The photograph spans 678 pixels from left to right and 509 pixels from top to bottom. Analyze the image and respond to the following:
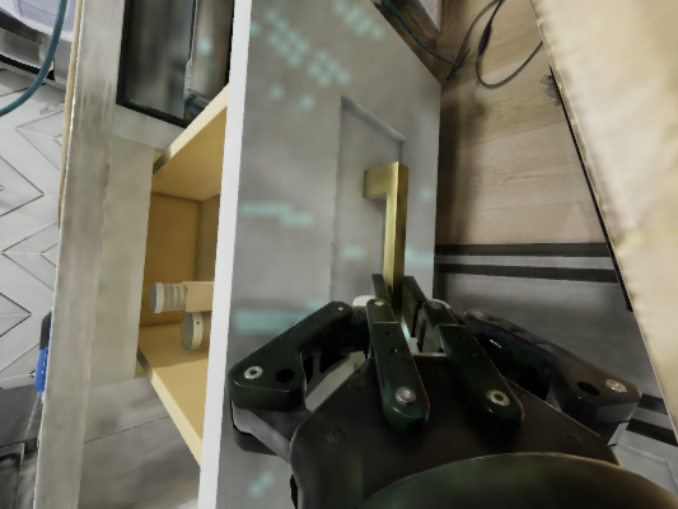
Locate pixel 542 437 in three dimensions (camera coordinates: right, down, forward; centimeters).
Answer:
(5.3, 4.7, 6.5)

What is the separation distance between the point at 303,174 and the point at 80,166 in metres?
0.292

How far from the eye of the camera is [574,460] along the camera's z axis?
3.6cm

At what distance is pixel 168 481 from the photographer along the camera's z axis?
0.375 m

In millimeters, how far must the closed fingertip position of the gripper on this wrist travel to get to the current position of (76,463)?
379

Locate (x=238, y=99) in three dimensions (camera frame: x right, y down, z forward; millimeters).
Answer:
(-44, -69, 121)

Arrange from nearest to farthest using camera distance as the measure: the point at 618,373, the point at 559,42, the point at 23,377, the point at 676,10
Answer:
the point at 676,10, the point at 559,42, the point at 618,373, the point at 23,377

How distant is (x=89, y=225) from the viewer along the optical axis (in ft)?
0.962

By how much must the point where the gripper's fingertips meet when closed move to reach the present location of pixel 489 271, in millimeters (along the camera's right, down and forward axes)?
(441, 31, 632)

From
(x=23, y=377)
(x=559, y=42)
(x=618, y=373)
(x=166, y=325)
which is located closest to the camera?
(x=559, y=42)

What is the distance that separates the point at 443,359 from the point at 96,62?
1.400 feet

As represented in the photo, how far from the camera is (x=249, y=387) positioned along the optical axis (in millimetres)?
77

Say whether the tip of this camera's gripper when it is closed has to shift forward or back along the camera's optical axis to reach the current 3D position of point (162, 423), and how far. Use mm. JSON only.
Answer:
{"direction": "forward", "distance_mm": 199}

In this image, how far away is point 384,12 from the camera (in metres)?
0.665

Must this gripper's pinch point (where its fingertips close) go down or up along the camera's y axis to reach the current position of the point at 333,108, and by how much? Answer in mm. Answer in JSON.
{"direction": "up", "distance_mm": 106}

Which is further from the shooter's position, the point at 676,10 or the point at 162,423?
the point at 162,423

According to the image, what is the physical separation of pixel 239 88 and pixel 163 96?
32.0cm

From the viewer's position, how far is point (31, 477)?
421 millimetres

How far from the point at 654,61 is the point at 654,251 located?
9.3 cm

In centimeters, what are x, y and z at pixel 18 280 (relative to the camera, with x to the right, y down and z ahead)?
(-76.8, 6.2, 68.9)

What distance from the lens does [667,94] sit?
0.115 metres

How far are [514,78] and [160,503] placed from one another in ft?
4.080

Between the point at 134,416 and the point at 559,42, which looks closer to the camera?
the point at 559,42

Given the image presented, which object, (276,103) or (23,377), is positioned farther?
(23,377)

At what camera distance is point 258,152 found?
121mm

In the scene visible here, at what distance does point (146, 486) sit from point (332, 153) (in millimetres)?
480

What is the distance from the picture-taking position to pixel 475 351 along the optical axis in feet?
0.283
